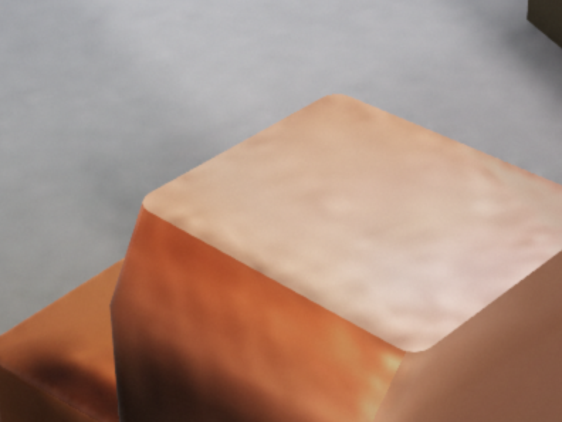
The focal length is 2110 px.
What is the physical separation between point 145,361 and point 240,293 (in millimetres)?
42

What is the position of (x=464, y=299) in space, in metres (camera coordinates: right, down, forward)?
(0.040, 0.019, 0.462)

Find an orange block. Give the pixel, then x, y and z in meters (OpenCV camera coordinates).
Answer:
(349, 247), at (0.016, 0.008, 0.478)

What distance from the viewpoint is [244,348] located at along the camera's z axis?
48.5 centimetres

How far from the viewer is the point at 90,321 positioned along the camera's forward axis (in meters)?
0.604

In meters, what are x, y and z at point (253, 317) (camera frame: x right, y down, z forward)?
(-0.006, 0.024, 0.480)

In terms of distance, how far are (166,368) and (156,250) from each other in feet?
0.103

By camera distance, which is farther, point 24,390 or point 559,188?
point 24,390

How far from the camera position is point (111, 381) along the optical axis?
1.913 feet

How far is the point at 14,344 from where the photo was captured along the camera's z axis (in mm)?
597

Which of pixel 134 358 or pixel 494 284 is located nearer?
pixel 494 284

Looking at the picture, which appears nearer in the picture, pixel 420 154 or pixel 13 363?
pixel 420 154

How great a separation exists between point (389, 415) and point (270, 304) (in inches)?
1.44

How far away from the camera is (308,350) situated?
0.471m

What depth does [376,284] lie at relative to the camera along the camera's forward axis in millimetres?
467

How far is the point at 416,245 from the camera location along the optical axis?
18.83 inches

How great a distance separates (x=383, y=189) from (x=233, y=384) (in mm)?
58

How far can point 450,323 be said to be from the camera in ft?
1.495
